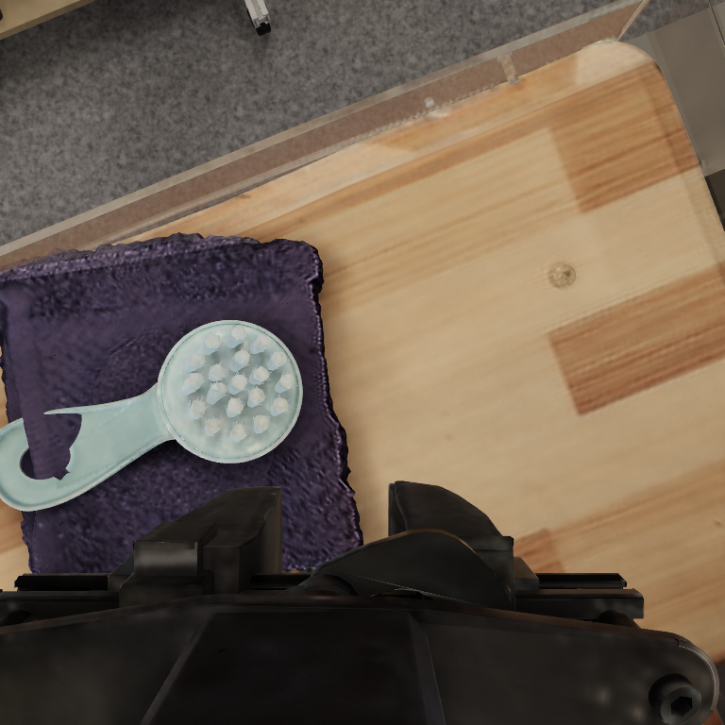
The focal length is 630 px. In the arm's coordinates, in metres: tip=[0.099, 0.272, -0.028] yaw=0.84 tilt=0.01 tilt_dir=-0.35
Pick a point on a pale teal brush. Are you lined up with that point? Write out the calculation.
Pale teal brush: pixel (240, 405)
Where the gripper would land: (342, 480)
Offset right in the picture ≈ -0.028 m
Offset up in the picture ≈ 0.026 m
Picture right, in the arm's axes = (cos(yaw), sin(yaw)) = (cos(0.84), sin(0.84)) = (0.667, 0.745)
Picture up, in the arm's axes = (-sin(yaw), cos(yaw)) = (-0.745, 0.667)
Move = offset right × picture right + offset up × picture up = -0.028 × (0.667, 0.745) + 0.026 × (-0.745, 0.667) = (-0.038, -0.004) m
New position = tip + move = (0.099, 0.272) + (-0.038, -0.004) = (0.061, 0.268) m
Length of the move = √((-0.038)² + (-0.004)²) = 0.038 m
Lined up (within 0.02 m)? 0.038 ≥ 0.02, so no
